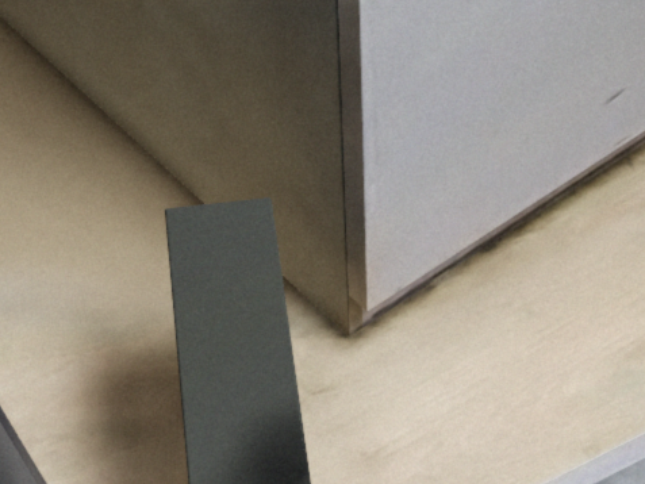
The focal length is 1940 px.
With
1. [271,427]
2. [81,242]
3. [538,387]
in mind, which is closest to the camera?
[271,427]

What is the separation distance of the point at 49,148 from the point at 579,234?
381mm

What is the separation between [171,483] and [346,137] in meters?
0.243

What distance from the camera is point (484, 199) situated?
1227 mm

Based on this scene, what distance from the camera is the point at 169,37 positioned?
4.087 ft

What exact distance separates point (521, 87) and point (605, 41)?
0.071m

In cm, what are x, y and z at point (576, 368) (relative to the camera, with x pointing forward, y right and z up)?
(123.5, 16.1, -8.0)

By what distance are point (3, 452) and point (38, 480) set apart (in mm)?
222

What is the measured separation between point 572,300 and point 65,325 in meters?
0.333

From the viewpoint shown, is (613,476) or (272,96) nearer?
(272,96)

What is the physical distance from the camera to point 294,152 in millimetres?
1183

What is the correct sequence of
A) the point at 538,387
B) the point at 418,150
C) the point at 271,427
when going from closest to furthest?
the point at 271,427 → the point at 418,150 → the point at 538,387

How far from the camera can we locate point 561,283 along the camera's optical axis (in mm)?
1283

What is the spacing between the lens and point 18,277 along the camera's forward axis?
51.23 inches

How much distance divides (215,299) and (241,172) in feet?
0.681

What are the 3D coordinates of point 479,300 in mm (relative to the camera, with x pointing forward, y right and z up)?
(1275, 103, -39)

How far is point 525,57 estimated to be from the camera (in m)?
1.162

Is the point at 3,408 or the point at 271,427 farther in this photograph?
the point at 3,408

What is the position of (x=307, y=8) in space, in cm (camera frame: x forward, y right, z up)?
(107.7, -0.8, 12.9)

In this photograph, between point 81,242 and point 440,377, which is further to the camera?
point 81,242

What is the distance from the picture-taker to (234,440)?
3.297 ft

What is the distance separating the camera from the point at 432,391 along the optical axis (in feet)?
4.022

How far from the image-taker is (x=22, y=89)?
142.5 cm
